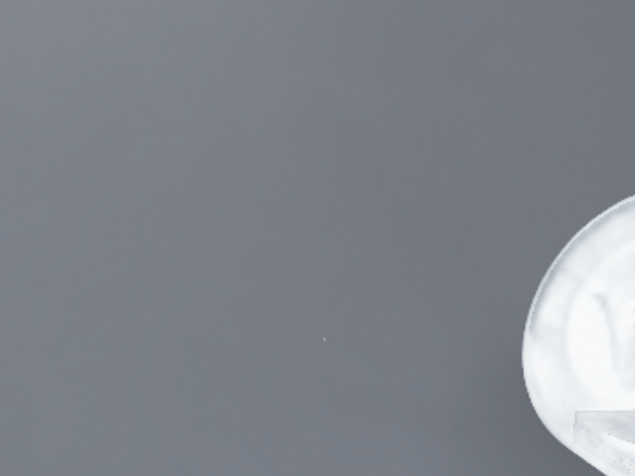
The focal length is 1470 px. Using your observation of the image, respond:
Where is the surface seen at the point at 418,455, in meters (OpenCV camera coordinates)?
(0.034, 0.074, 0.496)

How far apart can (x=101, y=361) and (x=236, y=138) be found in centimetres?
10.5

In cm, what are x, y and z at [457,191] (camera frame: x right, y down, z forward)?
(5.2, -1.7, 54.9)

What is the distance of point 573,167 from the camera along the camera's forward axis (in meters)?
0.544

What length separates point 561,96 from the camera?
56.2 centimetres

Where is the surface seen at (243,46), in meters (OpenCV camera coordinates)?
(-0.030, -0.078, 0.607)

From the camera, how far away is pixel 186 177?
0.578 meters

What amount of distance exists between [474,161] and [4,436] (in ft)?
0.657

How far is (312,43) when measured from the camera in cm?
60.1

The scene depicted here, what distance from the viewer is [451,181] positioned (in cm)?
55.2

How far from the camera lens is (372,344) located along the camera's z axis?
522 millimetres

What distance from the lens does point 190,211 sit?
1.868ft

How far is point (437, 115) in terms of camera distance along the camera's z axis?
1.868ft

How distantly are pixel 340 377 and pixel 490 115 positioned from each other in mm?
122

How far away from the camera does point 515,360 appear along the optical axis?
507 mm
